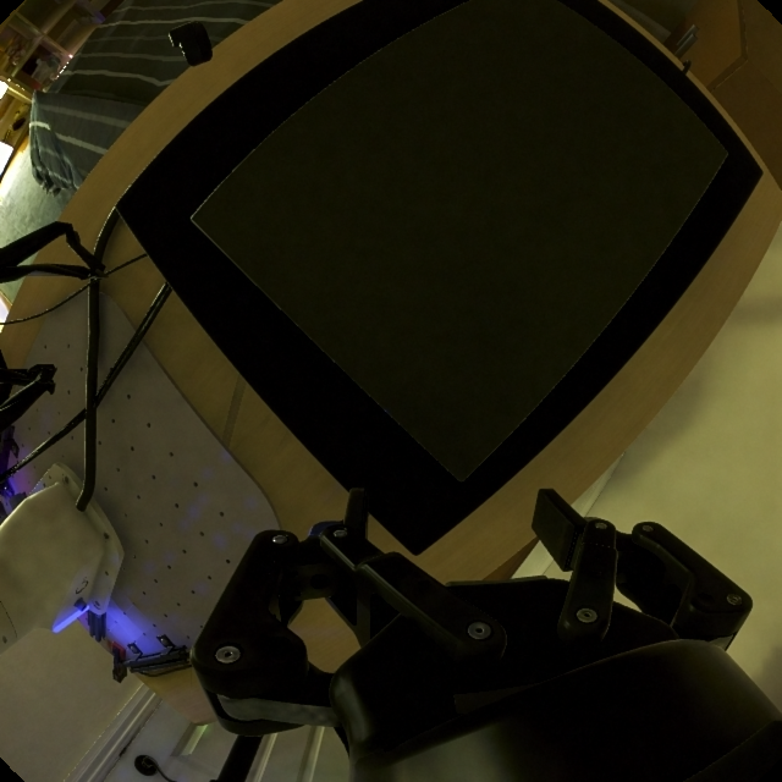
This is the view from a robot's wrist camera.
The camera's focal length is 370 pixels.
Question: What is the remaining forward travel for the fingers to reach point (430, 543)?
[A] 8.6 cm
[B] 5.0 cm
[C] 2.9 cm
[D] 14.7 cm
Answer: [B]

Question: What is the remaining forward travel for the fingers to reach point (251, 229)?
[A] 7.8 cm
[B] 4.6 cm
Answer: [B]

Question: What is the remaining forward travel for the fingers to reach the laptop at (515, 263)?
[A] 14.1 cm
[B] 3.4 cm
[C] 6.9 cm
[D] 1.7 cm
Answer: [B]

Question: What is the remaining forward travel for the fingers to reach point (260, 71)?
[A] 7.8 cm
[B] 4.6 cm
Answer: [A]

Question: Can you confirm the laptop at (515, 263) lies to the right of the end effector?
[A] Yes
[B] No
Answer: [A]

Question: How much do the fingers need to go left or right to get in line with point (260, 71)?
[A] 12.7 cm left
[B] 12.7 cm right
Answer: [A]

